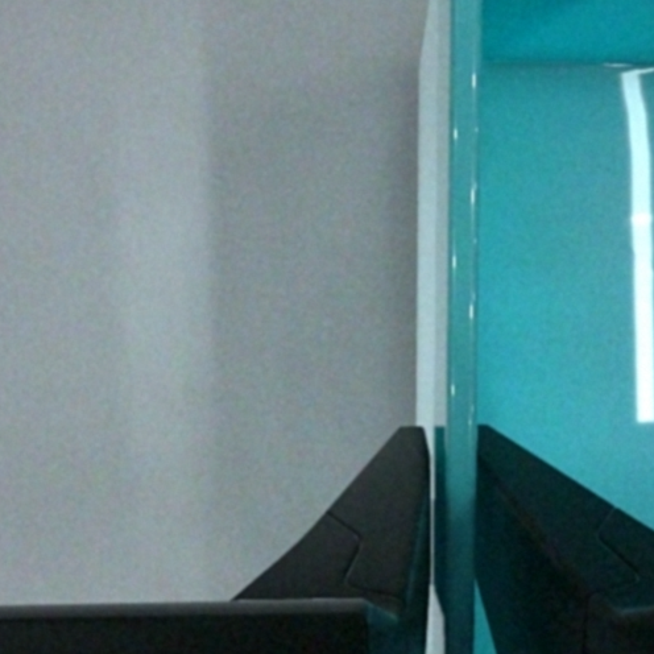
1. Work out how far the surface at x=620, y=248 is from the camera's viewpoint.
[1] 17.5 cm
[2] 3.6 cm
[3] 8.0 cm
1
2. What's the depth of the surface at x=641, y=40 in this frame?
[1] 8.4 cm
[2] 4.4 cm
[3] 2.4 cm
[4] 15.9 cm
4
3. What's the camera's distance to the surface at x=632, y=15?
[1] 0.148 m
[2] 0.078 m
1
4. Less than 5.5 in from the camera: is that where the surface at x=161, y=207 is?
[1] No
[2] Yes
1
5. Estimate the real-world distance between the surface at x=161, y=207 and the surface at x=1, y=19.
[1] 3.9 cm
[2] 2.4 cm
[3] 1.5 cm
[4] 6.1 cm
4
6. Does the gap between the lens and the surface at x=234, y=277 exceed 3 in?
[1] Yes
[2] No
1
